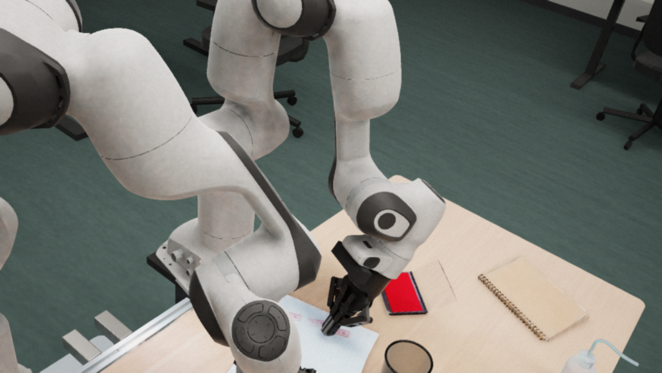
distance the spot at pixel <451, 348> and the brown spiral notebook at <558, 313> Best guess: 28.5 centimeters.
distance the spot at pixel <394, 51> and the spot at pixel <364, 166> Best guess: 26.4 centimeters.
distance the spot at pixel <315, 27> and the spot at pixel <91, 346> Best guess: 74.0 centimeters.
